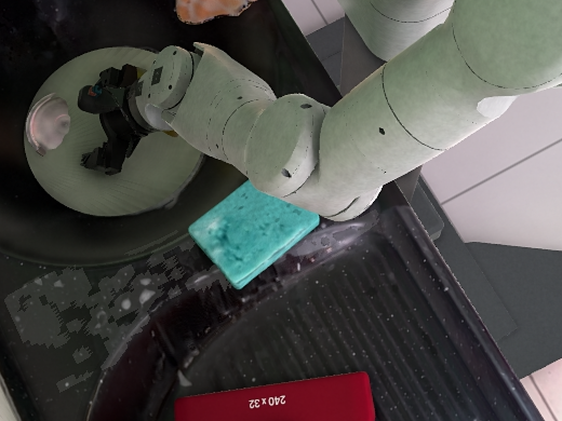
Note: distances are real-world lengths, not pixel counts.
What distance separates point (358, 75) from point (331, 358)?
0.36 meters

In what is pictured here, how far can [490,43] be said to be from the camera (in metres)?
0.77

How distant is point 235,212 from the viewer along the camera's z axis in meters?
1.21

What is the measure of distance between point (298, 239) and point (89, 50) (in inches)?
18.78

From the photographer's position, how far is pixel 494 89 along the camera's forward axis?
0.79 m

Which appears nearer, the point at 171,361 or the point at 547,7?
the point at 547,7

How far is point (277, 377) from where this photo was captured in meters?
1.25

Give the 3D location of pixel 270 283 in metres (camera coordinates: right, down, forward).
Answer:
(-0.013, 0.088, 1.256)

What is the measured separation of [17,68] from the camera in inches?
56.55

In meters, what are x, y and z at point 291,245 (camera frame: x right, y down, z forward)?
(0.012, 0.041, 1.206)

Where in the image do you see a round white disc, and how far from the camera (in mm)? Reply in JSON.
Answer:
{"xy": [42, 121], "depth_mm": 1434}

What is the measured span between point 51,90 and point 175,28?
0.650ft

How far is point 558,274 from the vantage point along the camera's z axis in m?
1.97

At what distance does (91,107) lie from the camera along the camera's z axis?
131.7cm

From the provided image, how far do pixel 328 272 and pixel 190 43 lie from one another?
408 mm

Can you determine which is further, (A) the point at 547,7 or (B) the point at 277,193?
(B) the point at 277,193

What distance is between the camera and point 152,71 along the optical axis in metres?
1.25

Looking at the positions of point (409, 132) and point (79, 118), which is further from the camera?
point (79, 118)
